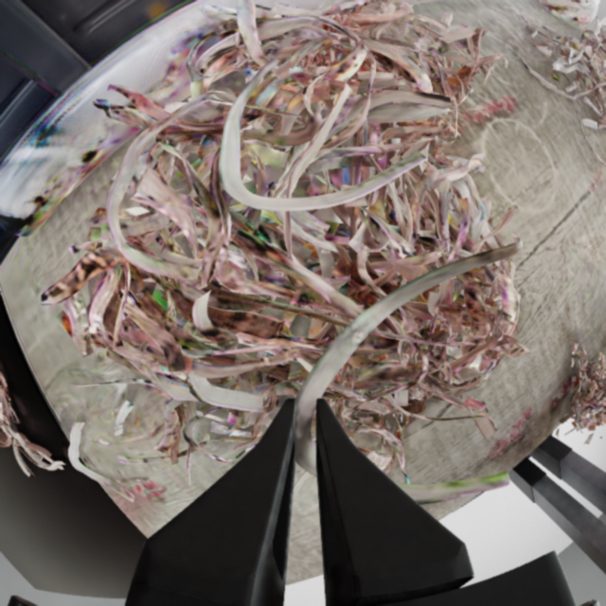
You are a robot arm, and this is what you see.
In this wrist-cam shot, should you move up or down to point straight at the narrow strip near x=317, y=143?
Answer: Up from the camera's view.
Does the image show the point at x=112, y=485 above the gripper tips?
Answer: No.
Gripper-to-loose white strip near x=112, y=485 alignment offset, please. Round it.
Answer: Move 0.24 metres to the left and 0.25 metres down.
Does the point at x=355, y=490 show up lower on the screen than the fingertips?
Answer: Yes.
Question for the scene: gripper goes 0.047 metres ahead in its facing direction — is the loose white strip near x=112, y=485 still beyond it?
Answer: Yes
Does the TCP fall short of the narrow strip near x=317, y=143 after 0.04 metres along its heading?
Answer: Yes
